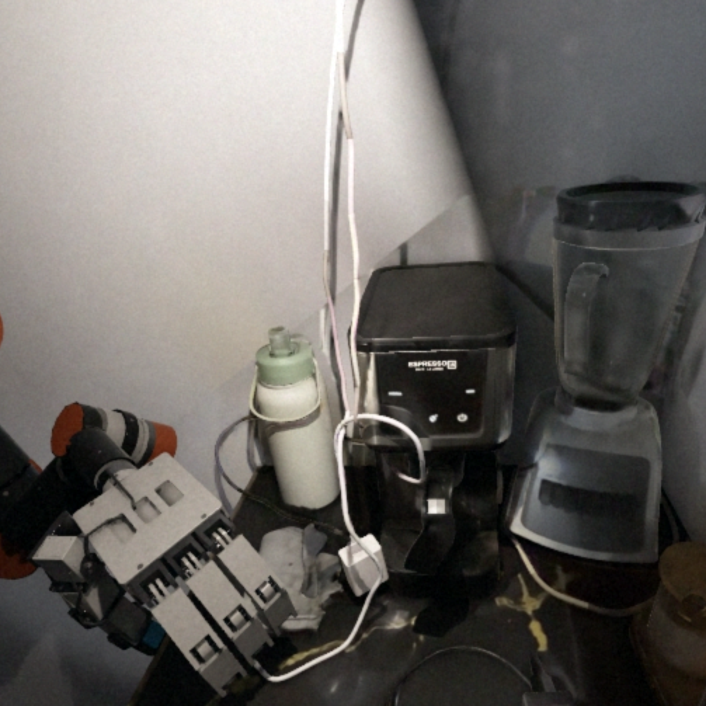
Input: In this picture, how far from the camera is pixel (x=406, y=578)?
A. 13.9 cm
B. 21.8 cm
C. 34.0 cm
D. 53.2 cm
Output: D
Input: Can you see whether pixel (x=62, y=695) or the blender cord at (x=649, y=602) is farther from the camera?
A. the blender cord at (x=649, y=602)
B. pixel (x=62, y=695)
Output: B
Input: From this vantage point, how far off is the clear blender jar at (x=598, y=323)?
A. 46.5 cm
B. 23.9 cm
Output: A
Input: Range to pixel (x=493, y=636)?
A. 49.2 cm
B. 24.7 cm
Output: A
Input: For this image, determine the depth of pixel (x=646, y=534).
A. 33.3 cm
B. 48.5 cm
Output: B
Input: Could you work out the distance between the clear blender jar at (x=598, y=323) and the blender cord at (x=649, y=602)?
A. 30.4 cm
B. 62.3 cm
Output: A
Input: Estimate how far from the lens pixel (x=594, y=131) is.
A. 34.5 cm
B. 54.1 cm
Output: B
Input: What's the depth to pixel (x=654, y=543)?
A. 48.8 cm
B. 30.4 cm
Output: A
